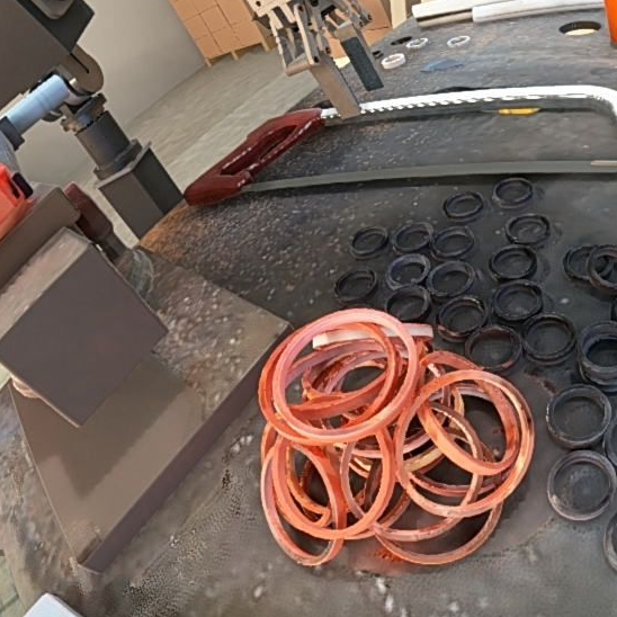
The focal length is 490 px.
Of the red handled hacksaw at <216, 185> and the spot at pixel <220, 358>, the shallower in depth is the spot at pixel <220, 358>.
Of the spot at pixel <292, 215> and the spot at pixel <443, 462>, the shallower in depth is the spot at pixel <443, 462>.
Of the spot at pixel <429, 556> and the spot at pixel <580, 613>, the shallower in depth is the spot at pixel <580, 613>.
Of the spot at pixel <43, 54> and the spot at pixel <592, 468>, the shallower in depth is the spot at pixel <592, 468>.
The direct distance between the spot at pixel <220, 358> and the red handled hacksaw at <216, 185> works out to 22 centimetres.
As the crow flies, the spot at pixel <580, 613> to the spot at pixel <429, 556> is 6 centimetres.
